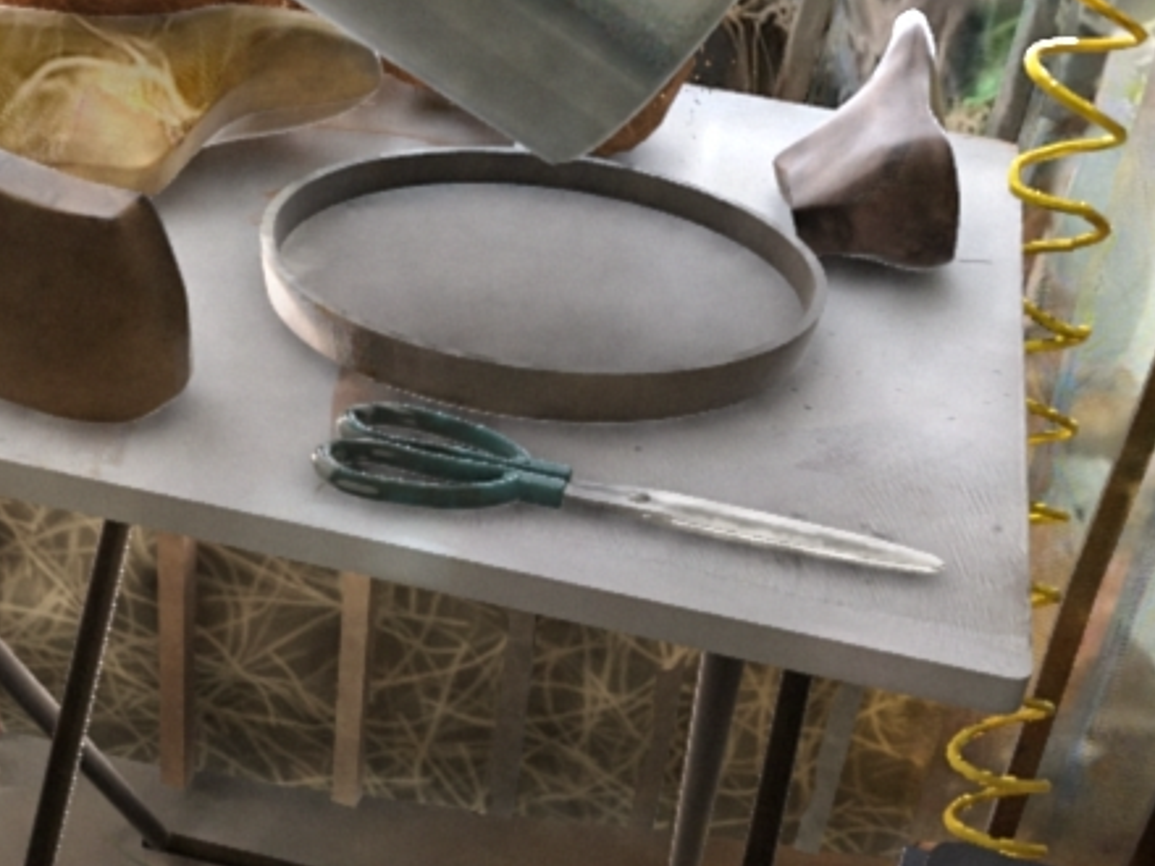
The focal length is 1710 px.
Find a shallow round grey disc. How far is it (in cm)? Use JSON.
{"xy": [675, 279], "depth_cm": 75.8}
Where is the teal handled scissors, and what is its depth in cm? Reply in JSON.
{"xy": [518, 471], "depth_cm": 59.8}
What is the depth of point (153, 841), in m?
1.329
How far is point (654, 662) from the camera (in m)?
1.351
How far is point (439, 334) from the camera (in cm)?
68.5
